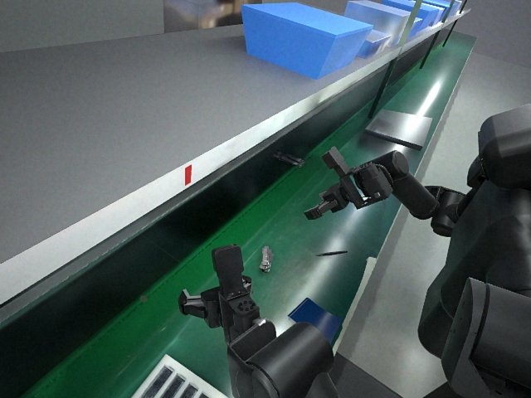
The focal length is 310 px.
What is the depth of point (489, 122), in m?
0.456
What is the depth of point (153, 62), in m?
0.863
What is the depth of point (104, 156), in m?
0.503
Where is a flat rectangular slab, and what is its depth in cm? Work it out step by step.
Location: (407, 127)
Opposite edges: (373, 118), (427, 134)
Apparent span = √((427 - 373)² + (134 - 118)²) = 56 px
True span ≈ 34.1 cm
Distance = focal length × true span / apparent span = 310 × 34.1 / 56 = 188.8 cm
